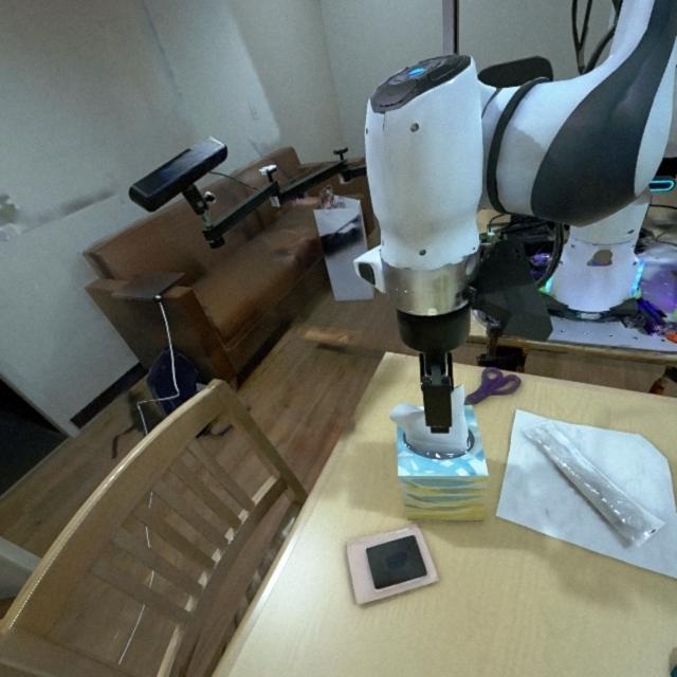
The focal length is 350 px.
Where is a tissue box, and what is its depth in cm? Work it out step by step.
Location: (441, 479)
Opposite edges: (398, 478), (485, 461)
Size in the image = sqrt((485 - 398)**2 + (478 - 461)**2) = 89 px
Physical size ~ 11.2 cm
Distance from the camera = focal length * physical size / size in the image = 350 * 11.2 / 89 = 44.0 cm
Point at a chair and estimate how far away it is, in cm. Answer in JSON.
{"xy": [169, 439], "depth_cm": 65.4}
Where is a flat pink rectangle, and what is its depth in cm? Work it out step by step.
Location: (396, 564)
Opposite edges: (351, 573), (429, 553)
Size in the image = sqrt((429 - 351)**2 + (573 - 553)**2) = 81 px
Physical size ~ 11.1 cm
Distance from the camera = focal length * physical size / size in the image = 350 * 11.1 / 81 = 48.0 cm
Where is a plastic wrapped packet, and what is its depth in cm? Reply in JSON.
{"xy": [587, 477], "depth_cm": 50.7}
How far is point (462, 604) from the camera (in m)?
0.442
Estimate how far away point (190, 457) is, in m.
1.696
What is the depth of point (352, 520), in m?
0.549
